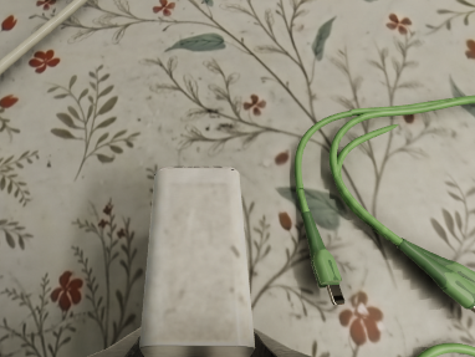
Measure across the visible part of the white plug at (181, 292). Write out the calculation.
Physical size ≈ 3.0 cm
Edge pixels: (144, 292), (249, 292)
Size in the image = 249 − 144 = 105 px
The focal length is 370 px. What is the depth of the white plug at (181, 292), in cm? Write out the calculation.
Depth = focal length × physical size / size in the image = 370 × 3.0 / 105 = 10.6 cm
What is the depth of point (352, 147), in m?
0.185
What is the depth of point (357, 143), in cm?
18.6
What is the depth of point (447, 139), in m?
0.189
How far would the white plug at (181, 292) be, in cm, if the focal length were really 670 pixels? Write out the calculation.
Depth = focal length × physical size / size in the image = 670 × 3.0 / 105 = 19.1 cm
